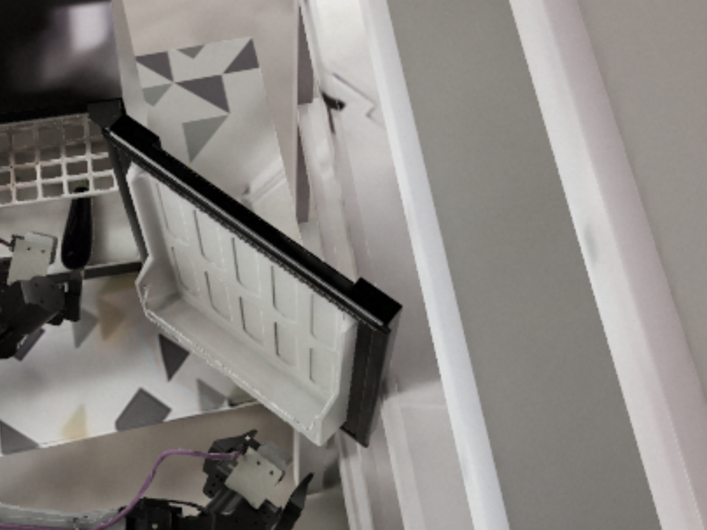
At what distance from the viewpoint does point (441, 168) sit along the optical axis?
1.046 metres

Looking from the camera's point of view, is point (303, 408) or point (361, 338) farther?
point (303, 408)

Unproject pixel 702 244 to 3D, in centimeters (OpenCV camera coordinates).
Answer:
(16.8, -1.0, 53.9)

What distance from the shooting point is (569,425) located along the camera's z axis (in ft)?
3.096

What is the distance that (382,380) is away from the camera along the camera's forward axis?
1.397m

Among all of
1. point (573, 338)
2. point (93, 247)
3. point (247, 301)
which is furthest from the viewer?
point (93, 247)

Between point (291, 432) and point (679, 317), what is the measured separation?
6.457ft

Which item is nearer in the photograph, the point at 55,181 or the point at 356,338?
the point at 356,338

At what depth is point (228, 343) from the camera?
5.303ft

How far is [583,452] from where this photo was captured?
3.065 feet

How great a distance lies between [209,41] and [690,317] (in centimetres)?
249.6

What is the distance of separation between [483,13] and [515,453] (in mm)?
460

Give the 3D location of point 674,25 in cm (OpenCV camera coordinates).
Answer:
(17.1, -12.8, 59.5)

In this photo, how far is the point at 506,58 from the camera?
1.104m

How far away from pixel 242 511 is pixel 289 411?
342 millimetres

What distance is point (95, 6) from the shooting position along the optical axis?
1356mm

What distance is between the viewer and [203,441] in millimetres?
2418

